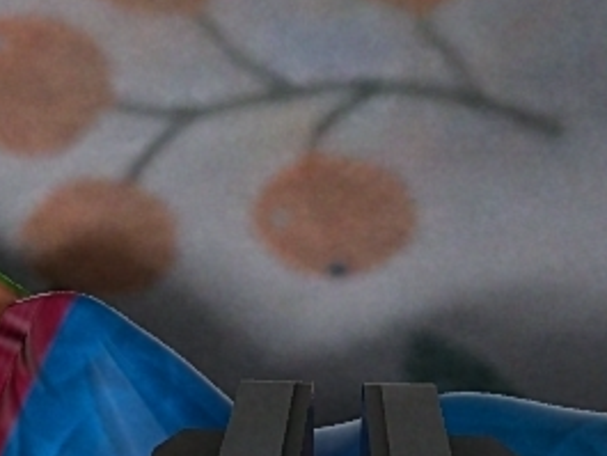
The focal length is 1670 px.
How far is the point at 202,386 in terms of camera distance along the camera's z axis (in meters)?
0.217

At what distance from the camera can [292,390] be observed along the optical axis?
0.152 m

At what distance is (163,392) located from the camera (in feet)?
0.698

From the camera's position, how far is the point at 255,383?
153 millimetres

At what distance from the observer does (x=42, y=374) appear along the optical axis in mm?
214

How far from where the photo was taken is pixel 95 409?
212 millimetres

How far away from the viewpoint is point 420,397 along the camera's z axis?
0.150 meters

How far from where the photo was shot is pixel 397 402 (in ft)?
0.489

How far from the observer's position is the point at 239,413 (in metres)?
0.146
